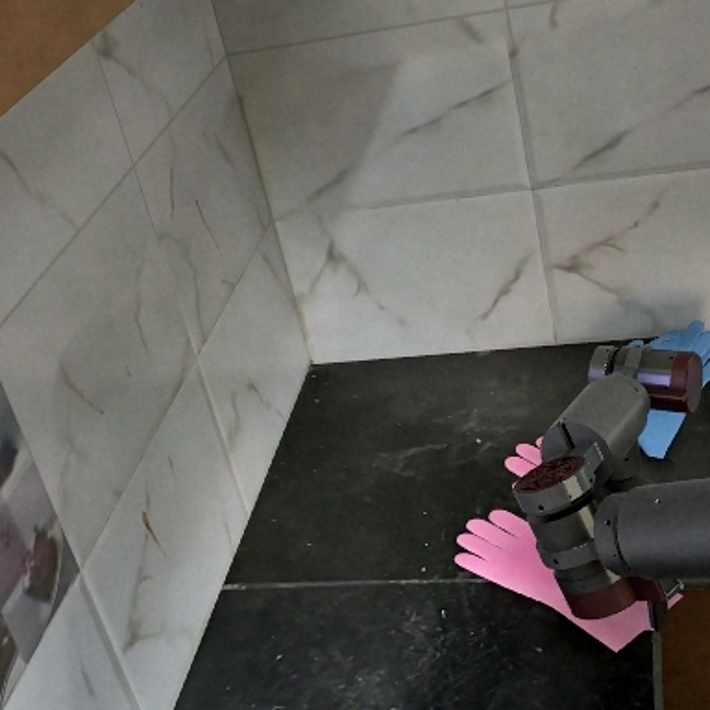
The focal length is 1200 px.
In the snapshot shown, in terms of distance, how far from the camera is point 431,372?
7.027 feet

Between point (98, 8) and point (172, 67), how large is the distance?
0.904m

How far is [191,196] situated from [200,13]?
1.032 ft

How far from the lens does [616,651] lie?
58.97 inches

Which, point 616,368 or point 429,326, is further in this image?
point 429,326

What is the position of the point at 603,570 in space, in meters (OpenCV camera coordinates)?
(0.224, 0.194, 1.098)

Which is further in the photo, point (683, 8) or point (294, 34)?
point (294, 34)

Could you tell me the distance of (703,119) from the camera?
186.5cm

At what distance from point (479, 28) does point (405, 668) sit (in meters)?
0.963

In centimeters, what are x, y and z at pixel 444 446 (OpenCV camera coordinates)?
(14.4, 14.7, 194.3)

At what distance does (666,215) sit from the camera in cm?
196.2

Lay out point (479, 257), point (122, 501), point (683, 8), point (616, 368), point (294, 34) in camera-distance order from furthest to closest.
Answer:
point (479, 257)
point (294, 34)
point (683, 8)
point (122, 501)
point (616, 368)

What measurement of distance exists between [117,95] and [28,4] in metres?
0.810

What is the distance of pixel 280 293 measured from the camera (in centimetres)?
212.2

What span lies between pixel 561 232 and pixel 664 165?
200mm

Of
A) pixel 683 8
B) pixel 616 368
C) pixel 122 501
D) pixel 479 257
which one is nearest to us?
pixel 616 368

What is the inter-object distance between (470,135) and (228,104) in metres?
0.398

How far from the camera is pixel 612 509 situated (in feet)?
3.489

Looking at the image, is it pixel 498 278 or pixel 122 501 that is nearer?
pixel 122 501

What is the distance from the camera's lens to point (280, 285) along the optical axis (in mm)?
2125

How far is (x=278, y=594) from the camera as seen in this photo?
1722 millimetres

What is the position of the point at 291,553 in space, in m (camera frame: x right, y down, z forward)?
(-0.095, 0.295, 1.793)

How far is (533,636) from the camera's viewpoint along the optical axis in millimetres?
1551
